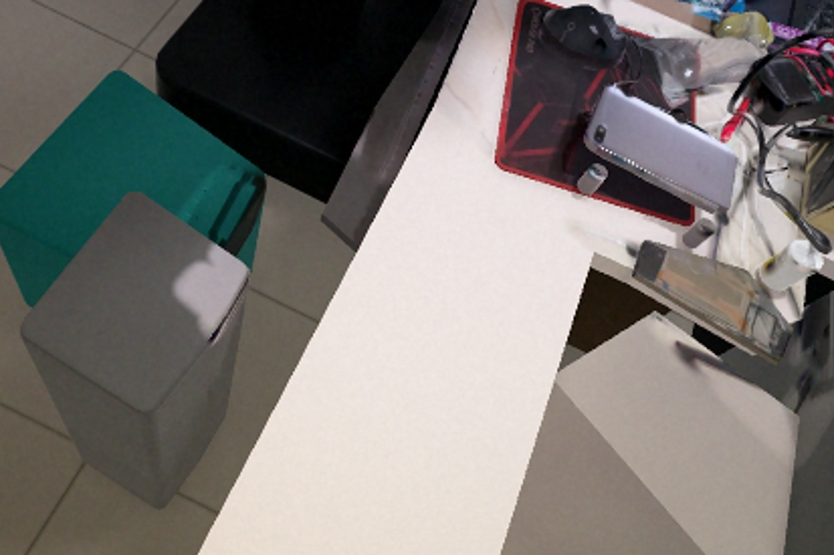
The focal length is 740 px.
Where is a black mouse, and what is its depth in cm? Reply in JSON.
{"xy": [598, 35], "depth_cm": 78.0}
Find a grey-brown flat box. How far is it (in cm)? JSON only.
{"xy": [738, 297], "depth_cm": 68.6}
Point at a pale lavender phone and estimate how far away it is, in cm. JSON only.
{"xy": [627, 120], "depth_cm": 71.0}
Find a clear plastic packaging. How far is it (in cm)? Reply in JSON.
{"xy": [689, 63], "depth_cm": 81.2}
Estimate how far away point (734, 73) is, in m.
0.82
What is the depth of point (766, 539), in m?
0.60
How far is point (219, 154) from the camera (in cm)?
117.4
